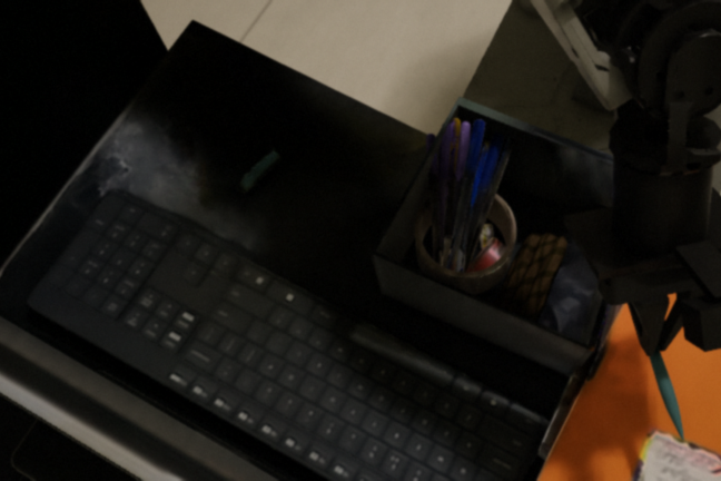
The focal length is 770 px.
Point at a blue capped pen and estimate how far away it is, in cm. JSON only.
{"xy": [462, 204], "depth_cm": 64.9}
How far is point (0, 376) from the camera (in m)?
0.323
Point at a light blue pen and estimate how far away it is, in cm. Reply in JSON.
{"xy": [660, 379], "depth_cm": 52.5}
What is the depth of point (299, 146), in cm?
74.6
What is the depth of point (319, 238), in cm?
70.9
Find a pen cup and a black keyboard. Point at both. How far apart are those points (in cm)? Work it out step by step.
Pen cup: at (496, 272), depth ≈ 64.9 cm
Black keyboard: at (203, 323), depth ≈ 66.7 cm
Difference in the image plane ≈ 25.7 cm
Depth difference = 66.7 - 64.9 = 1.8 cm
Total distance = √(difference in the image plane² + depth difference²) = √(25.7² + 1.8²) = 25.8 cm
